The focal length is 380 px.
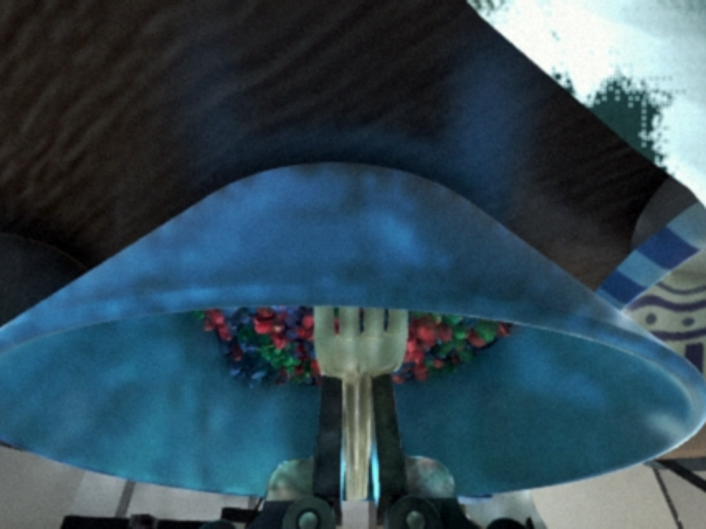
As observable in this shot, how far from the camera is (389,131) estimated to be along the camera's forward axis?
10.1 cm

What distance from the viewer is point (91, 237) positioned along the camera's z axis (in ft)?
0.438

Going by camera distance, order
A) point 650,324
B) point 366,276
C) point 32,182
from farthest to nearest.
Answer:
point 650,324
point 32,182
point 366,276

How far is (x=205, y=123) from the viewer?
0.099m

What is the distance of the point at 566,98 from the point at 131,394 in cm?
16.3

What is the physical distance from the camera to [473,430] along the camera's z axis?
16.2cm

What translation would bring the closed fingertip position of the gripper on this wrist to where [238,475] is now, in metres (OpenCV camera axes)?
(-0.052, 0.052, 0.040)

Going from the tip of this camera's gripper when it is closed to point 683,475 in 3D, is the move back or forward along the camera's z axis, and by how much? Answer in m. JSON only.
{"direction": "forward", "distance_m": 0.693}

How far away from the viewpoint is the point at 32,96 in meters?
0.093

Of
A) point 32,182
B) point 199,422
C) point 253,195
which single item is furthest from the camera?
point 199,422

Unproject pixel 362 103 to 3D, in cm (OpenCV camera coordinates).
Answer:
(0.2, -4.0, 9.5)

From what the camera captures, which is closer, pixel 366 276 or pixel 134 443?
pixel 366 276

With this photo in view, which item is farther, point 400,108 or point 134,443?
point 134,443

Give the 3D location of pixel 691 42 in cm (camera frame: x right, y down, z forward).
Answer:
(3.4, -2.2, 3.8)

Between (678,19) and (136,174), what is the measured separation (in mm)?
123

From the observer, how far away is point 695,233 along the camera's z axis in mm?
73

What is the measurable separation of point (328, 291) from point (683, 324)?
0.159 metres

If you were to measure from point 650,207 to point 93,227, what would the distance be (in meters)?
0.178

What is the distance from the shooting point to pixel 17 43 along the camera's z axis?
83 mm

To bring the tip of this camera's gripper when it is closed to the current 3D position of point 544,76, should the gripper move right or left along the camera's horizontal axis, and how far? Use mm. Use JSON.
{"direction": "right", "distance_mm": 44}

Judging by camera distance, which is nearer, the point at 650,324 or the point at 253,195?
the point at 253,195

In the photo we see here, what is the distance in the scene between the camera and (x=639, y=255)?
0.272 feet

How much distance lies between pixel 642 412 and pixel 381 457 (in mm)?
67

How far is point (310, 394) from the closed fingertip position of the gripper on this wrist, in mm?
66

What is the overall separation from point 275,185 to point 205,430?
0.127 metres

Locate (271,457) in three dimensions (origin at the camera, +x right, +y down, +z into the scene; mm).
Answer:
(-38, 90, 175)

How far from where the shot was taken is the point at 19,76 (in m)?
0.089
